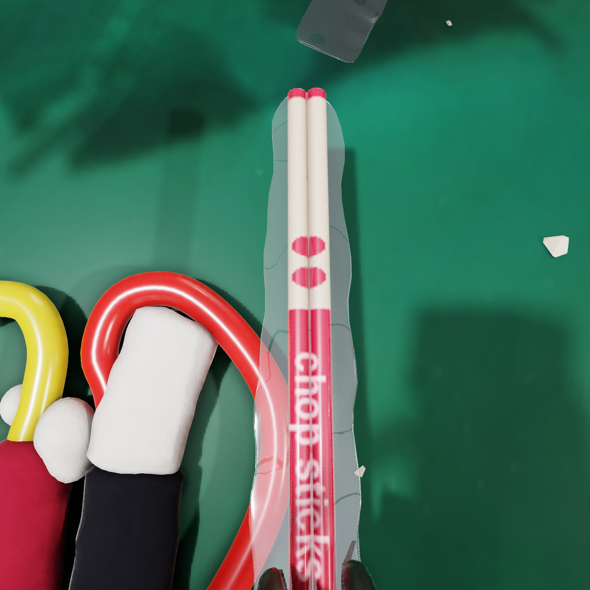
Along the viewing direction, how far away is the surface at (203, 315)? Reply in plain English. Its depth is about 12.9 centimetres.
dist the wrapped chopsticks at (303, 411) to the surface at (522, 395)? Reply in plain English. They're about 7.8 centimetres apart.
Give me the depth of the wrapped chopsticks at (303, 411). Reply in plain English. 9.9 centimetres.
please estimate depth for the surface at (522, 395)
Reply in plain English. Roughly 14.2 centimetres.
Figure out whether the surface at (175, 373) or the surface at (144, 85) is nearer the camera. Reply in plain English. The surface at (175, 373) is closest.
